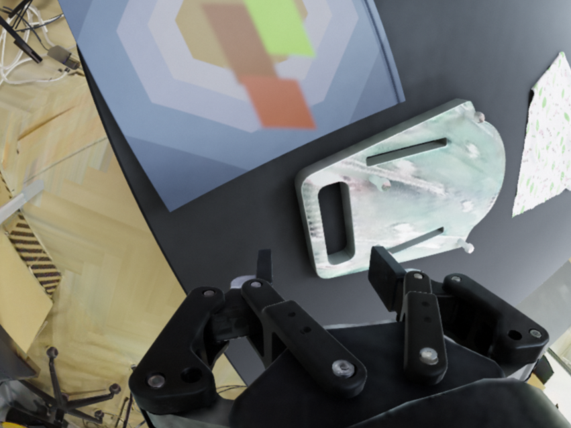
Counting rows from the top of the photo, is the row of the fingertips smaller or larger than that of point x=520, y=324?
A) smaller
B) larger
A
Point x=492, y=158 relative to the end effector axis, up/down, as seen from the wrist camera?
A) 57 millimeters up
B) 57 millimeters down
A
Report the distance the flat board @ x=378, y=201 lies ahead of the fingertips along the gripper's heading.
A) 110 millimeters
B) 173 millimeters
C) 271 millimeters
A
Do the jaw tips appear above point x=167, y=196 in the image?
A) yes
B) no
B
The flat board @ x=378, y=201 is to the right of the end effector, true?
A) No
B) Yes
B
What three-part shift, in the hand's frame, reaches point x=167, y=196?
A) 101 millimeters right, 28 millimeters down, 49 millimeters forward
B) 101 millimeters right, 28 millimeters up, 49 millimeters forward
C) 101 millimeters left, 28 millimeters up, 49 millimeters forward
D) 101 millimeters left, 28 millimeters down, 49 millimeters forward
C
